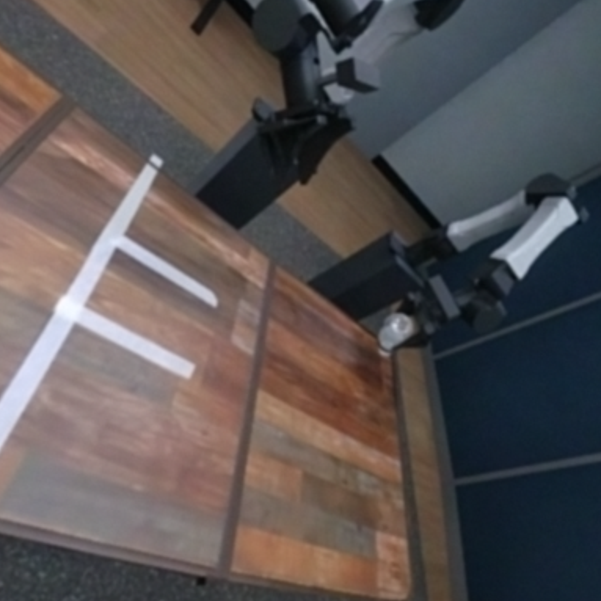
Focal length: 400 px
> In this picture, how far from the camera is the point at [344, 46], in mm? Digits only.
563
> Has the point at [582, 598] got more than 1100 millimeters of space between it and the camera? Return a boolean.
True
> which is nearer, the point at [116, 234] or the point at [168, 518]
point at [168, 518]
> How far is it from the point at [344, 46] over to the point at [506, 469], in mm? Digits only.
2347
> The point at [168, 518] to the point at [582, 598], how far, in mm? Digits only.
2065
> What depth would a depth sensor at the camera report for the point at [83, 300], in mm? Digits only.
533
> How much further from the lens than the point at [176, 167] is the point at [506, 469], in mm? Digits only.
314
> Next, the distance between the point at [83, 300] and the point at [176, 167]. (in mm) Digits only.
1518
